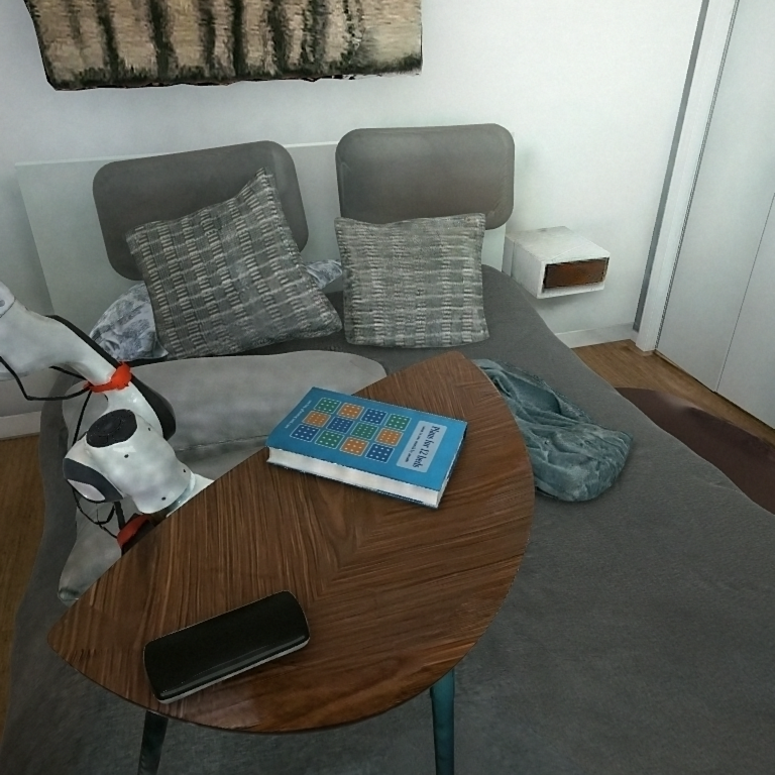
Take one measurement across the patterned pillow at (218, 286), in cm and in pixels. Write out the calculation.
Actual size ≈ 46.3 cm
Edge pixels: (153, 317), (298, 250)
Size in the image = sqrt((298 - 153)^2 + (317 - 250)^2) = 160 px
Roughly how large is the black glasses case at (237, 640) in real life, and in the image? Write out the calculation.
Actual size ≈ 15.2 cm
Edge pixels: (146, 677), (304, 614)
Size in the image = sqrt((304 - 146)^2 + (677 - 614)^2) = 170 px
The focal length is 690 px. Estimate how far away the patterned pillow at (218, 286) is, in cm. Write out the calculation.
Distance = focal length * actual size / size in the image = 690 * 46.3 / 160 = 199.7 cm
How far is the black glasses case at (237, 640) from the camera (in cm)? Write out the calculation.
Distance = focal length * actual size / size in the image = 690 * 15.2 / 170 = 61.7 cm
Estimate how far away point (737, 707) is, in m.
1.16
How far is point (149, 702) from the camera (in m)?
0.63
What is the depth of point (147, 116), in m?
2.24
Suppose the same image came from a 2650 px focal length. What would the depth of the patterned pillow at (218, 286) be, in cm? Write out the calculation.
Distance = focal length * actual size / size in the image = 2650 * 46.3 / 160 = 766.8 cm
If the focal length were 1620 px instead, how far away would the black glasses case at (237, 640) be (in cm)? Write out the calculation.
Distance = focal length * actual size / size in the image = 1620 * 15.2 / 170 = 144.8 cm
